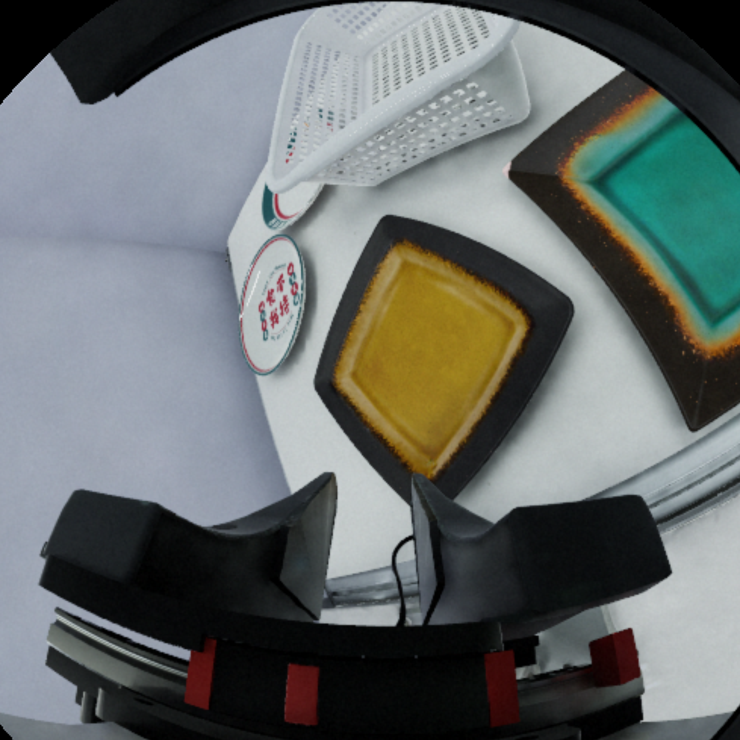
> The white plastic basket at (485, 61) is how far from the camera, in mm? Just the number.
123
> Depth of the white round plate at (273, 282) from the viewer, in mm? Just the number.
480
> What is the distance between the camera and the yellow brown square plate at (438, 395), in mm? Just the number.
261
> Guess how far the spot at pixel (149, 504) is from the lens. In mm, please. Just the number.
35
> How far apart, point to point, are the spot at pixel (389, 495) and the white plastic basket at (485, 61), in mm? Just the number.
345
